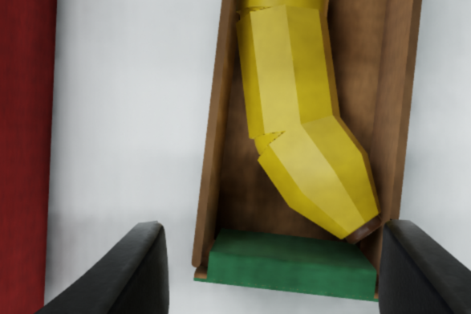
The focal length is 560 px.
fingertips—the toy banana at (330, 171) distance in centimeters? 3.9 centimetres.
Advance the TCP 8 centimetres along its approach direction: would it remain short of the spot at (42, 259)? Write 1 for yes and 0 for no. 0
How close are the fingertips to the spot at (22, 277), distance-wise in centimeters? 9.0 centimetres.
